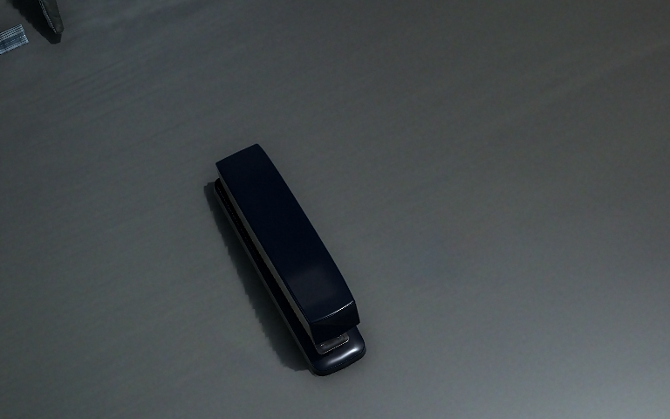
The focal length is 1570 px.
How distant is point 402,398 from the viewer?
783 mm

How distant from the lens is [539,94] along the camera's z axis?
0.849 metres

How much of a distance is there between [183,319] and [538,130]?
0.214 metres

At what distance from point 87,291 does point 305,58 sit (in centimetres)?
17.5

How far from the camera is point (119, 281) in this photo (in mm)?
811

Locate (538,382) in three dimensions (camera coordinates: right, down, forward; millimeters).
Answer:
(102, 86, 785)

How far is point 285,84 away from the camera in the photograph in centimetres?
85.5

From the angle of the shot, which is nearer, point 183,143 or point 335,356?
point 335,356

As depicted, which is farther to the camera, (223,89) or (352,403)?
(223,89)

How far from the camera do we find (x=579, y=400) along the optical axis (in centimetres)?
78.1

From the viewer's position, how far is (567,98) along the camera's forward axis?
2.783 feet

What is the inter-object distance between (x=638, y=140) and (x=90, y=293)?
0.984 ft

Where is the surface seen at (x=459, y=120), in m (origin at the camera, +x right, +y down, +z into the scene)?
(0.067, -0.048, 0.844)

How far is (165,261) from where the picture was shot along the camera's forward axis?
81.5cm

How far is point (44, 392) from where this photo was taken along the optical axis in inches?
31.03

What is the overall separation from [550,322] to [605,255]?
0.047 meters

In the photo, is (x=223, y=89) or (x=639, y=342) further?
(x=223, y=89)

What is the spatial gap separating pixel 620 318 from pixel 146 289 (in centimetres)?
24.2

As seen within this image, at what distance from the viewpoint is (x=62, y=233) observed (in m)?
0.823

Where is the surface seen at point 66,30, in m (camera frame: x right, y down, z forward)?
(-0.149, -0.099, 0.872)

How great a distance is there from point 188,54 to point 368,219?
14.0cm
